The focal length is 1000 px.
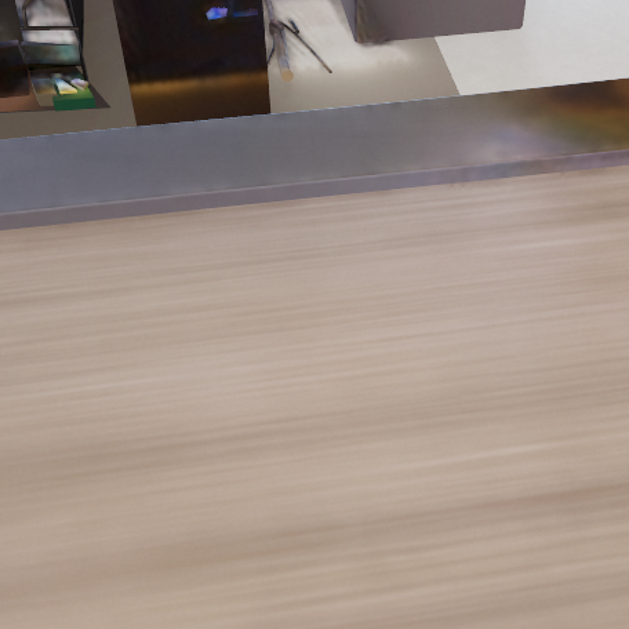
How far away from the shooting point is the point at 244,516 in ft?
0.625

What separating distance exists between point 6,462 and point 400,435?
8.0 cm

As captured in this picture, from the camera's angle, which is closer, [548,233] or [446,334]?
[446,334]

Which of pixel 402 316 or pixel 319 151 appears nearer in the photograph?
pixel 402 316

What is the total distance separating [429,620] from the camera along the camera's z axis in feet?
0.567

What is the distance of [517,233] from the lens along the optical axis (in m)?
0.249

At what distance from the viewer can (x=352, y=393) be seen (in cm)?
21.2

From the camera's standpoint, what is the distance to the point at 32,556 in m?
0.186

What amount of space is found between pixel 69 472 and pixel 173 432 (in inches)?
0.86

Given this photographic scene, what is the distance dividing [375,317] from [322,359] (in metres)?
0.018

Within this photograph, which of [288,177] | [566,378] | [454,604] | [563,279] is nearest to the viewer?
[454,604]

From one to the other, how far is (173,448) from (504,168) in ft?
0.390

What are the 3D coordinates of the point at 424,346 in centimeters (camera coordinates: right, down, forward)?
(2.4, 0.7, 22.2)

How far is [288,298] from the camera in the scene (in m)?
0.234

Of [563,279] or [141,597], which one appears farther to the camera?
[563,279]

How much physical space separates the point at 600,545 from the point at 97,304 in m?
0.125

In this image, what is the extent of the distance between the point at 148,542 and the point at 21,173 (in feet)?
0.389

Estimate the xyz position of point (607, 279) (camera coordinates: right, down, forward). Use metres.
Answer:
(0.070, -0.008, 0.236)

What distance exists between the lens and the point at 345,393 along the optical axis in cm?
21.2

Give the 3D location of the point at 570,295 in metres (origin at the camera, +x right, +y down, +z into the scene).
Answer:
(0.060, -0.004, 0.232)

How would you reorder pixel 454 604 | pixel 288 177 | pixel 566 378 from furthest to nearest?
pixel 288 177 > pixel 566 378 > pixel 454 604

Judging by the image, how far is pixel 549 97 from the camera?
0.929 feet

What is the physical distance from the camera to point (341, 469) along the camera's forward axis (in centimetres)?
19.8
